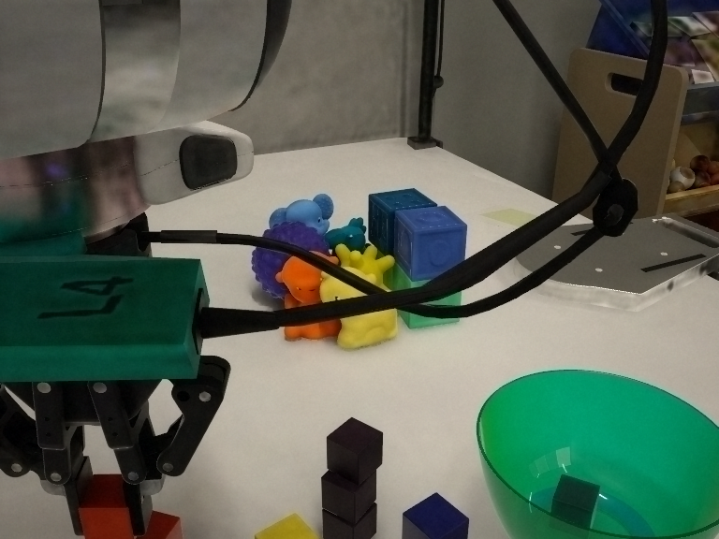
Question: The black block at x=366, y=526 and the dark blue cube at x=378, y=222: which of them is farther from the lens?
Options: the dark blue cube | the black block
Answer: the dark blue cube

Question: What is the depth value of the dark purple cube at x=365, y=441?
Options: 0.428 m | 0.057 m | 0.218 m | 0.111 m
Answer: 0.428 m

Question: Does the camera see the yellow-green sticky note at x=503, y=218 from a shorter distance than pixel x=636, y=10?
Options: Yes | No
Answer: Yes

